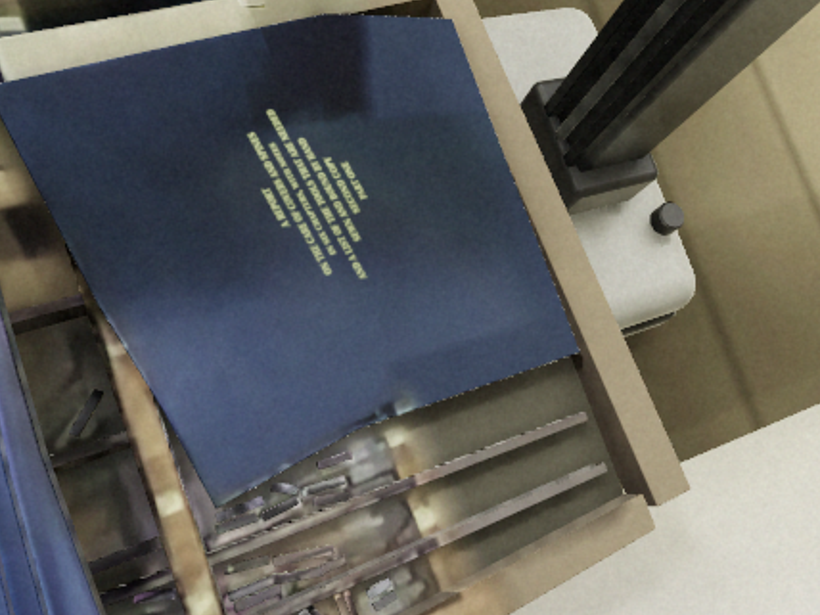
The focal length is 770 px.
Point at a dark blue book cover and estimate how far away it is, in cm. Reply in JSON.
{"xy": [284, 158], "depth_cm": 41.8}
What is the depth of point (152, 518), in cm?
35.3
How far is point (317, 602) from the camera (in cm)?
35.5
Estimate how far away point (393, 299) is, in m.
0.419
